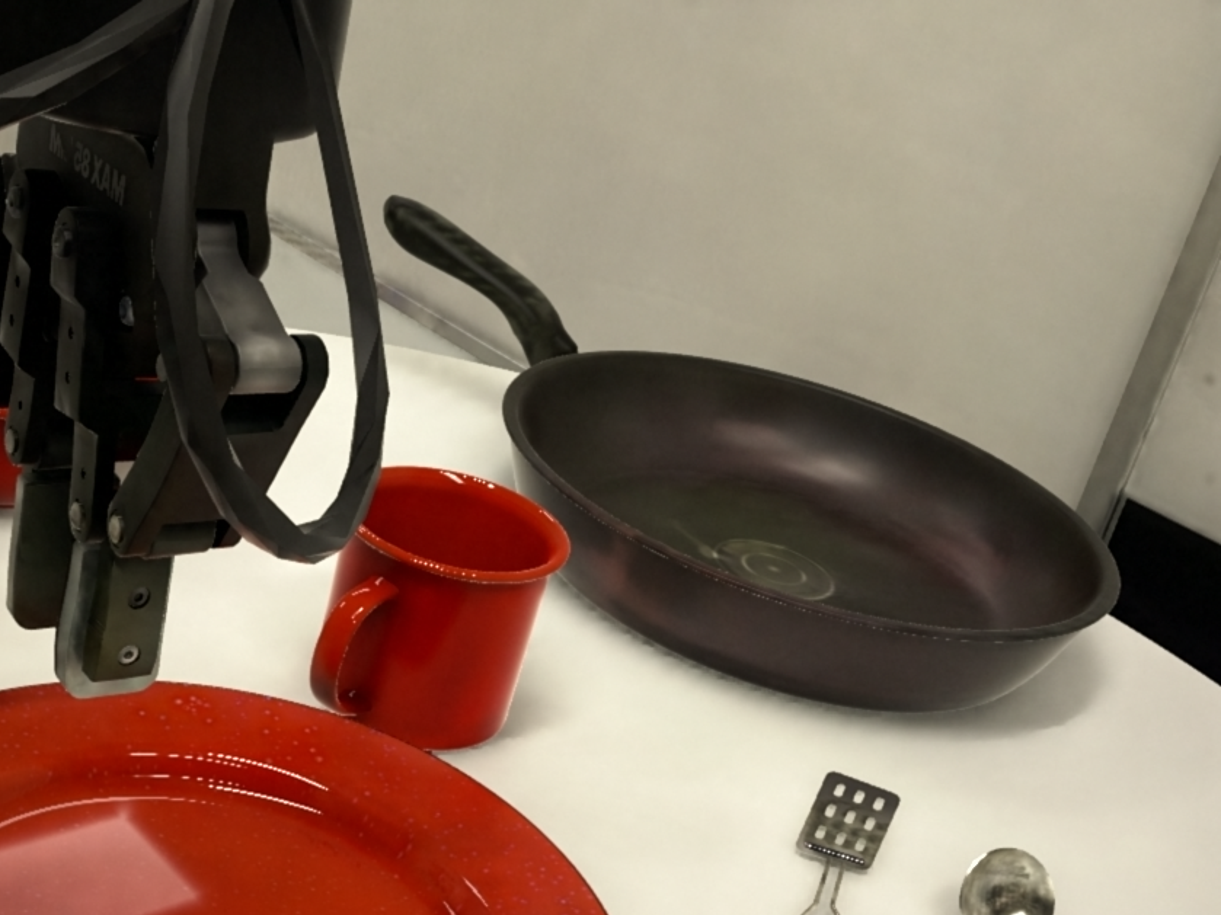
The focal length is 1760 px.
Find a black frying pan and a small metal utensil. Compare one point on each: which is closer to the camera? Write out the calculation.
Black frying pan: pixel (959, 576), depth ≈ 94.6 cm
Small metal utensil: pixel (833, 780), depth ≈ 72.3 cm
Depths: 72.3 < 94.6
Closer: small metal utensil
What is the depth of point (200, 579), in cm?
75.5
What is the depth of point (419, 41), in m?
1.635
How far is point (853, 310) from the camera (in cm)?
132.1
